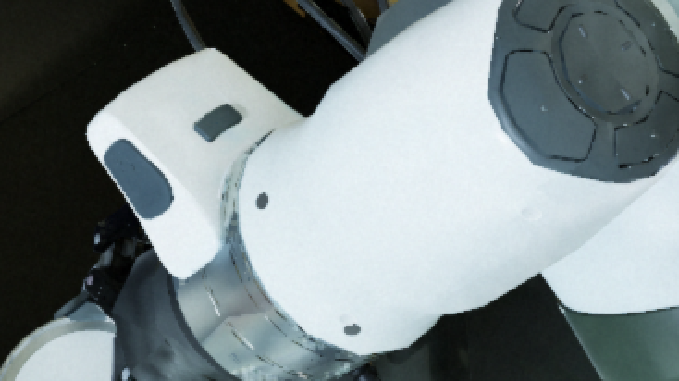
As seen in the photo, which lies farther from the camera: pixel (239, 259) or pixel (531, 370)?
(A) pixel (531, 370)
(B) pixel (239, 259)
(A)
Using depth, how far is pixel (43, 293) from pixel (580, 263)?
(A) 99.2 centimetres
(B) 216.9 centimetres
(C) 45.3 centimetres
(C)
Less than 45 centimetres from the camera: is that where pixel (43, 293) is?
(A) Yes
(B) No
(B)
